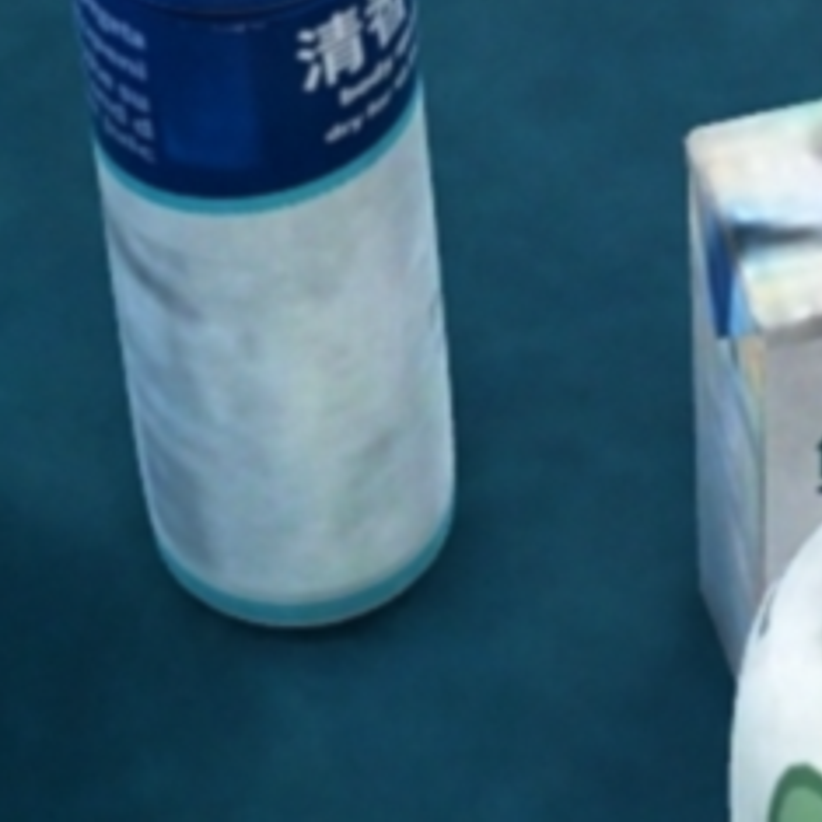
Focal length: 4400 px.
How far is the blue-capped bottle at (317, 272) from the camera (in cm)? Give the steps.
Physical span ≈ 4.8 cm
Edge pixels: (115, 295), (436, 260)
Span in the image = √((436 − 115)² + (295 − 260)²) = 323 px
Depth = focal length × physical span ÷ span in the image = 4400 × 4.8 ÷ 323 = 65.4 cm
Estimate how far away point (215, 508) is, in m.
0.68
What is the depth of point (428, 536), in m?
0.70
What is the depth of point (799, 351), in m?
0.62
